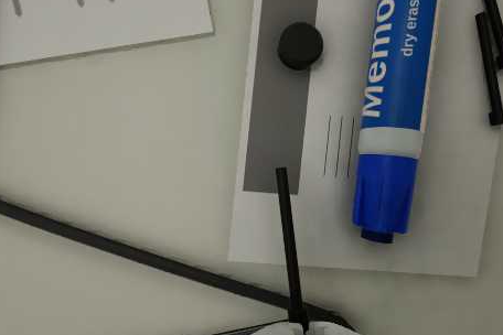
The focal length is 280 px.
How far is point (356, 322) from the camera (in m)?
0.11
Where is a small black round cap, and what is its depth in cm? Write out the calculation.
Location: (297, 52)
Edge pixels: (283, 62), (316, 28)
Span in pixels = √((316 − 283)² + (62 − 28)²) = 47 px
True span ≈ 1.6 cm
Depth = focal length × true span ÷ span in pixels = 280 × 1.6 ÷ 47 = 9.5 cm
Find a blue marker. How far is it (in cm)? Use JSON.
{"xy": [381, 125], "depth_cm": 8.8}
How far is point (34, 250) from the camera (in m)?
0.10
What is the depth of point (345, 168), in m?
0.10
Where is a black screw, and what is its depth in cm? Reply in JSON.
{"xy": [287, 223], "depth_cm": 7.2}
